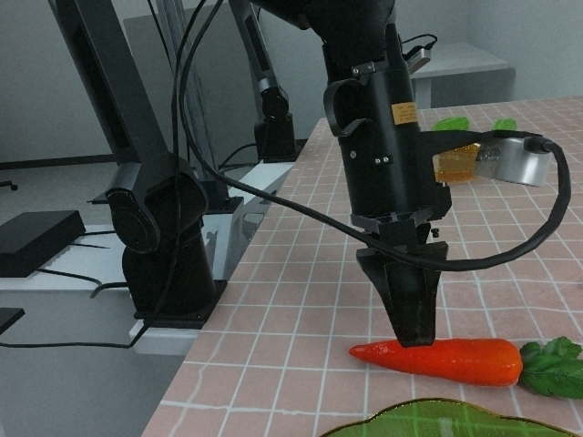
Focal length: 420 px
Going by depth from the camera, is pixel <325, 381> the nearer one relative to pixel <357, 57>? Format: JSON
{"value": false}

From where this photo was taken, how far away is pixel <32, 400>? In centimeters, please. Format: JSON
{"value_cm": 92.7}

What's the distance from my viewpoint to pixel <224, 316>? In centimeters, please. Format: JSON
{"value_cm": 49.0}

How far off is pixel <223, 288> from whoever took this picture? In centimeters, please. Format: JSON
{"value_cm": 53.5}

In three-dimensional space, how far apart are pixel <32, 400> and pixel <490, 375>? In centimeters, please. Format: JSON
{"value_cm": 97.7}

Estimate how far from the lens pixel <99, 56> is. In centimeters, please. Format: JSON
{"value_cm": 39.2}

